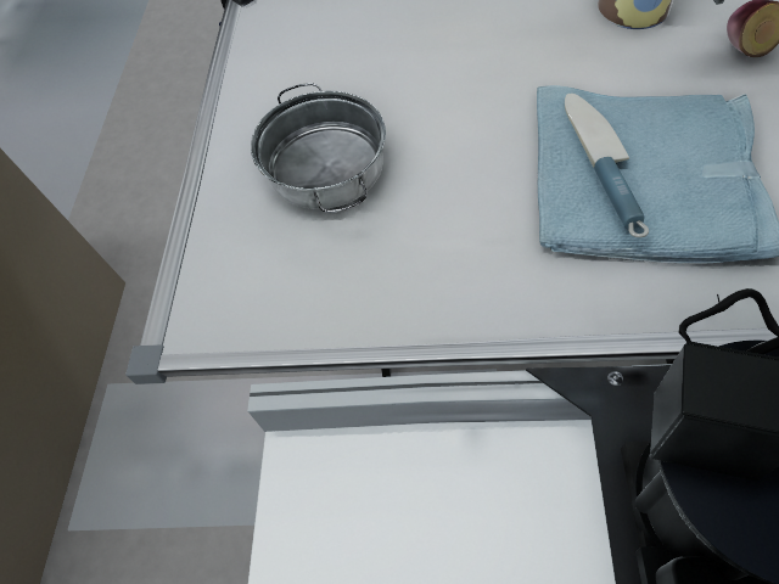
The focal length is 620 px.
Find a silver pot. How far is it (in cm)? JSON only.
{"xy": [313, 158], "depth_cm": 47.4}
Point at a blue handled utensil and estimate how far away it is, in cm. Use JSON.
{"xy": [583, 114], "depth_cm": 46.7}
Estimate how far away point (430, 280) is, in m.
0.413
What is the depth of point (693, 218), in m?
0.415
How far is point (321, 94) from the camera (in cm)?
47.3
